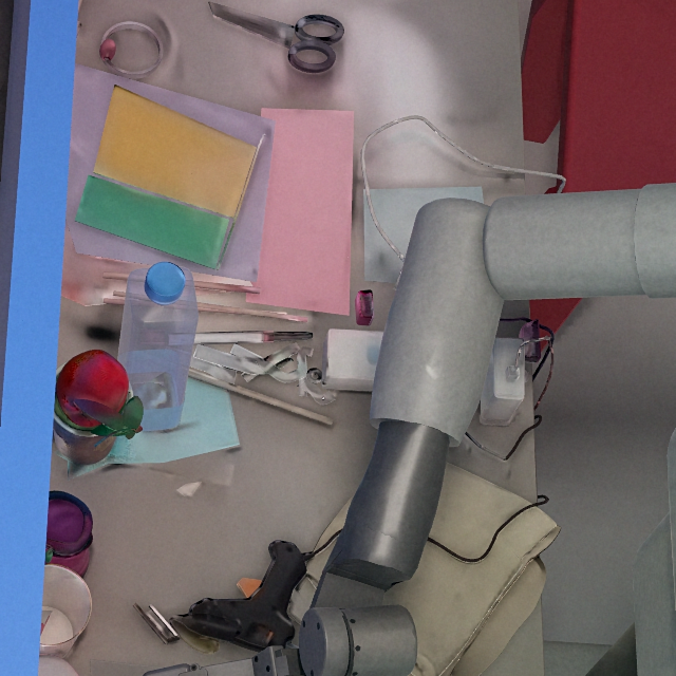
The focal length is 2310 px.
The distance separating the lavender sheet at (239, 251) and the red ornament at (92, 390) is roughly 0.3 m.
From where the picture was taken, the black glue gun at (232, 617) is about 2.1 m away.
In the real scene, the white marker pen at (212, 340) and the black glue gun at (232, 617) are separated by 0.3 m, point to point.
